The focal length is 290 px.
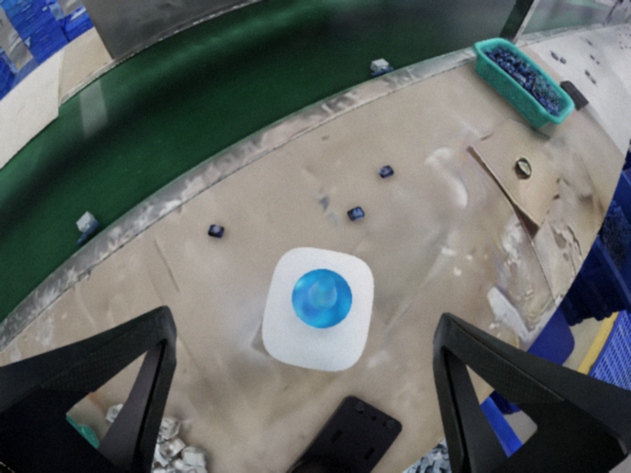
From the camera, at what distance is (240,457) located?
0.236m

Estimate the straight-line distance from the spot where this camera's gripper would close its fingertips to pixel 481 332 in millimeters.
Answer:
58

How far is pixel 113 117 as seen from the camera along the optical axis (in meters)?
0.399

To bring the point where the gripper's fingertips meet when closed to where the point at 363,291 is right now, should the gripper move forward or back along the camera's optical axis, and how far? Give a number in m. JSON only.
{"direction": "forward", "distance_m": 0.060}

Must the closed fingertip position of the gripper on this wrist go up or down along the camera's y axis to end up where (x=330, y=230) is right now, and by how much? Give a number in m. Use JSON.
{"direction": "up", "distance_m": 0.039}

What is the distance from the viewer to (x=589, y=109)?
461 millimetres

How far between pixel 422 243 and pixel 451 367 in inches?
9.99

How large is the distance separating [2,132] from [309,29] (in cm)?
82.0

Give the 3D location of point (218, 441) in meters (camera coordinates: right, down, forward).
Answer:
(-0.102, 0.216, 0.241)

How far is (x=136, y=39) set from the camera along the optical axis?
45.1cm

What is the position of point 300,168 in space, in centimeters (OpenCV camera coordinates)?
(-1.9, -8.4, 35.4)

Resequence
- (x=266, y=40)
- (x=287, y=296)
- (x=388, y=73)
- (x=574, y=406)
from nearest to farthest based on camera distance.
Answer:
(x=574, y=406) → (x=287, y=296) → (x=388, y=73) → (x=266, y=40)

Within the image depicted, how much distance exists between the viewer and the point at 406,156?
1.201 feet

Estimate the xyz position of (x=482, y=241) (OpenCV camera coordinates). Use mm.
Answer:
(210, 7, 326)

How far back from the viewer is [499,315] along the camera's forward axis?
29.3 cm

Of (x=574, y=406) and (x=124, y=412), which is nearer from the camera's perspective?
(x=574, y=406)

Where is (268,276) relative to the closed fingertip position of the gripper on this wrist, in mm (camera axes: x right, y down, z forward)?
(-46, 10, 212)

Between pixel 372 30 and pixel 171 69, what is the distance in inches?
16.11

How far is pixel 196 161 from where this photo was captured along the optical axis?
364 mm

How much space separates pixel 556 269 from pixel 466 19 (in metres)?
0.682

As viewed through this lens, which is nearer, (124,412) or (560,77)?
(124,412)

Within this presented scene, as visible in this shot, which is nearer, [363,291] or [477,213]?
[363,291]

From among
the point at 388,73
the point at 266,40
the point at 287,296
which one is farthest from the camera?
the point at 266,40

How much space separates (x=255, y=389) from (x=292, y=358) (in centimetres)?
15.5

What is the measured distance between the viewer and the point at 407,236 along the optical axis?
32.6 centimetres

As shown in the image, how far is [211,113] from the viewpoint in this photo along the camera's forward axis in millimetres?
395

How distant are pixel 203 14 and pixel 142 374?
0.740 metres
